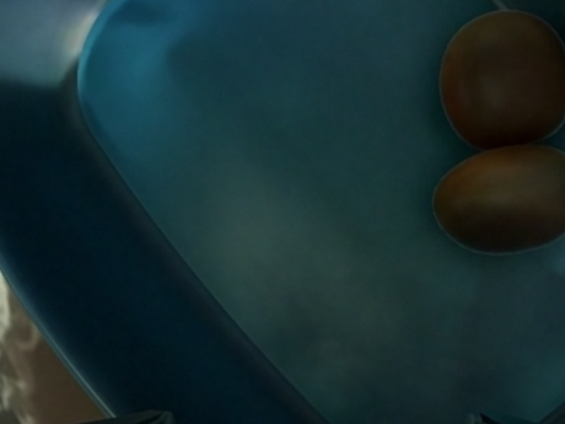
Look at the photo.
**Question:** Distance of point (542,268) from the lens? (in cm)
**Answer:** 11.8

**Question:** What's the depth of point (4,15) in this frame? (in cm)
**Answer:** 10.9

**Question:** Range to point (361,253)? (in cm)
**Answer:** 12.8

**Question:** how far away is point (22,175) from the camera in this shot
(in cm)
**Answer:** 11.1

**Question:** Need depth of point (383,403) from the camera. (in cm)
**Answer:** 13.0

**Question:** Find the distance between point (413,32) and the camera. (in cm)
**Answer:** 12.0

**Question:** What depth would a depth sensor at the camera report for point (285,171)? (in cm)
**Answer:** 12.9

